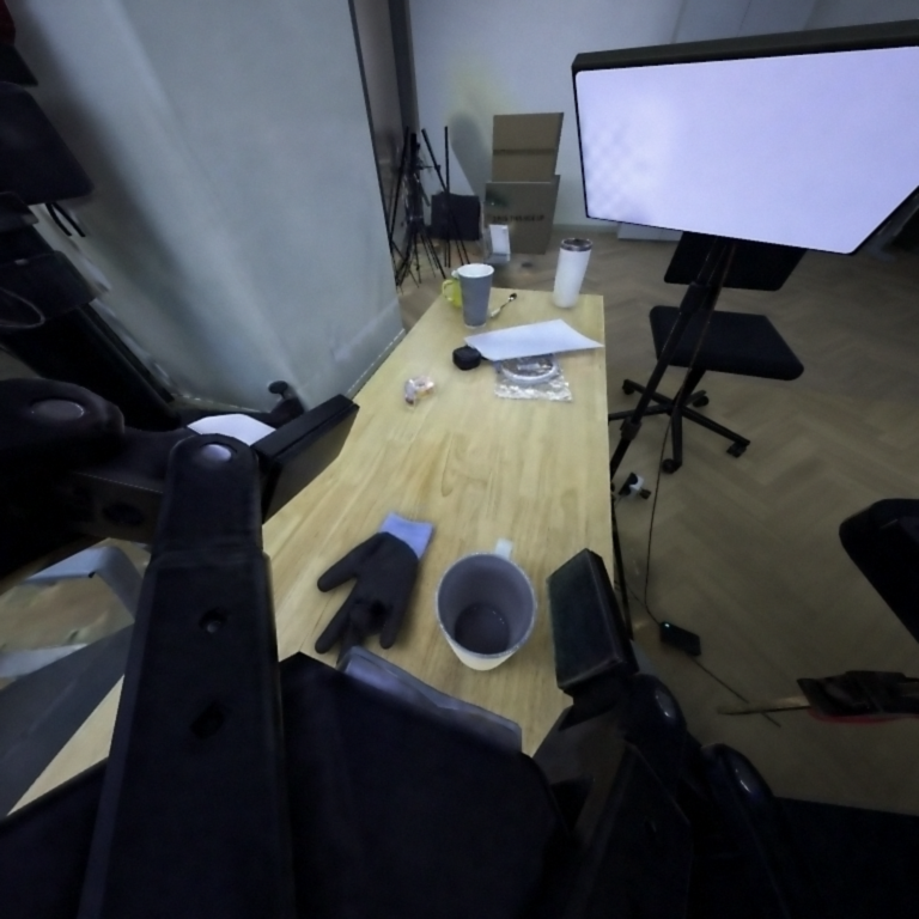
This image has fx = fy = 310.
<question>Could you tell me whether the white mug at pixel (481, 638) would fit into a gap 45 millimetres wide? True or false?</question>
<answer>False.</answer>
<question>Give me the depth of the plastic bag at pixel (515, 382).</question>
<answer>661 millimetres.</answer>
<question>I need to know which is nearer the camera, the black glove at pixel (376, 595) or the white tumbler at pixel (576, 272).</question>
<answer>The black glove.</answer>
